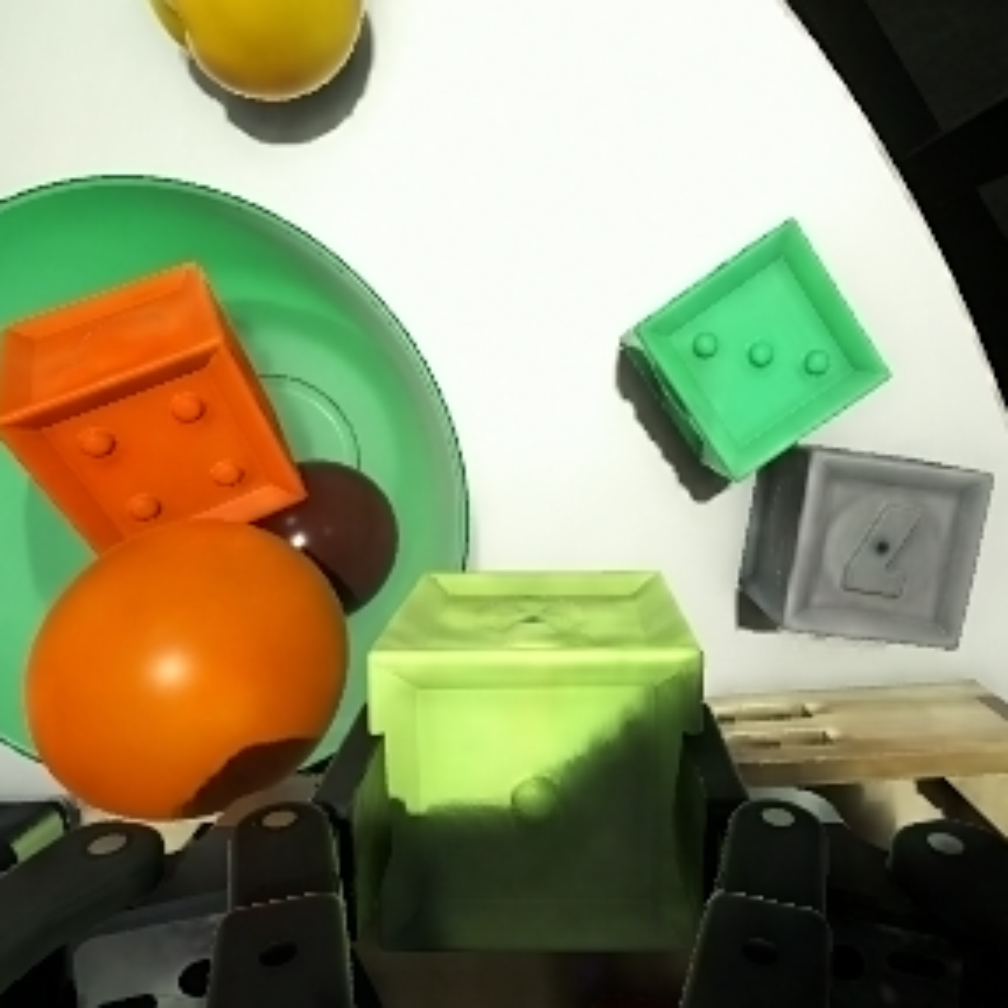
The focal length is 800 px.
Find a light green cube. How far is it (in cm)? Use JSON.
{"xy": [544, 792], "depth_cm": 13.2}
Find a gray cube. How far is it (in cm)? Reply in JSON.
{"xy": [862, 575], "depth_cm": 23.6}
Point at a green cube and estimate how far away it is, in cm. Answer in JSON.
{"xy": [761, 330], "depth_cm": 22.7}
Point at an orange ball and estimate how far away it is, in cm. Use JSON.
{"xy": [243, 631], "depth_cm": 17.1}
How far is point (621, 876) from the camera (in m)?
0.14
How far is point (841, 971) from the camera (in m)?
0.10
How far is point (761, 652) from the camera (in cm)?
29.4
